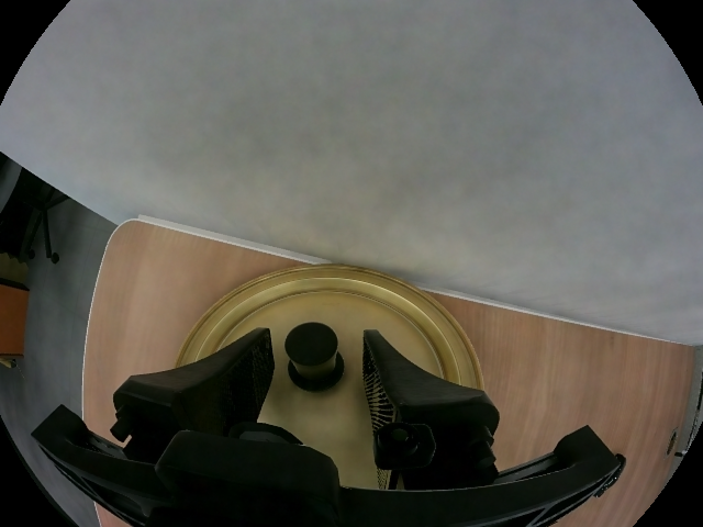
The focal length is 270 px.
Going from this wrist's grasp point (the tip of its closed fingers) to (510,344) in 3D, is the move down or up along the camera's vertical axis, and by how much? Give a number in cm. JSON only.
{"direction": "down", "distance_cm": 3.0}

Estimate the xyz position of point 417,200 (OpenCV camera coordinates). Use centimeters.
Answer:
(2.2, -2.1, 8.5)

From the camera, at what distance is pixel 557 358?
18.7 cm

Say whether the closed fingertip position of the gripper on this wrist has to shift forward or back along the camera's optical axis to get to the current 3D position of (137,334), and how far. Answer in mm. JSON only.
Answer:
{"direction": "forward", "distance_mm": 51}

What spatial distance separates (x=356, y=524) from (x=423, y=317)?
143 millimetres

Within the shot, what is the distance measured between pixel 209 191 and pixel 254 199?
1.03 inches

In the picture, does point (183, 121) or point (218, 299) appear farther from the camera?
point (218, 299)

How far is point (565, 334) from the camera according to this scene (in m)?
0.193

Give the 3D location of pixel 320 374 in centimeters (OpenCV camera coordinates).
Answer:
(-1.4, 4.9, 11.0)

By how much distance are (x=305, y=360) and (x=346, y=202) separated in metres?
0.064

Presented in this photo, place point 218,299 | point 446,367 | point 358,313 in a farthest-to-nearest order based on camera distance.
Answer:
point 218,299
point 358,313
point 446,367

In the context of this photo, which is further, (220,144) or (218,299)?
(218,299)

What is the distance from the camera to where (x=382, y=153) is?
0.066 metres

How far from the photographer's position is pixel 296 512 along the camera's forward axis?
1.8 centimetres

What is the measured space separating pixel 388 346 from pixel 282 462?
0.246 feet

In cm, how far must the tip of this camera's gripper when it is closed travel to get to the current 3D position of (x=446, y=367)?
7.2

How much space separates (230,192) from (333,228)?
0.175ft

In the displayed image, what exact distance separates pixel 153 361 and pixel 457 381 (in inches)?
8.69

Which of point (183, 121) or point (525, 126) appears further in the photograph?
point (183, 121)

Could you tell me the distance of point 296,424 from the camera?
10.1 centimetres

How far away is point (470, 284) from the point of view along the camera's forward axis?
6.66 inches

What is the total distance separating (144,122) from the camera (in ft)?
0.208

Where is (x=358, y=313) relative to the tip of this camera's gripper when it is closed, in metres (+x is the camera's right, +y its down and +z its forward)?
(0.019, -0.008, 0.042)

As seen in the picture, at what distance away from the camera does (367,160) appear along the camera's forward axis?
0.233 ft

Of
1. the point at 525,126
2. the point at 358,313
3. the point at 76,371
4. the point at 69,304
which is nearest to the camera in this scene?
the point at 525,126

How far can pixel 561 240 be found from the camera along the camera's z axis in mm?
79

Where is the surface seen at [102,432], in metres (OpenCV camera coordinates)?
(-0.242, 0.164, 0.137)
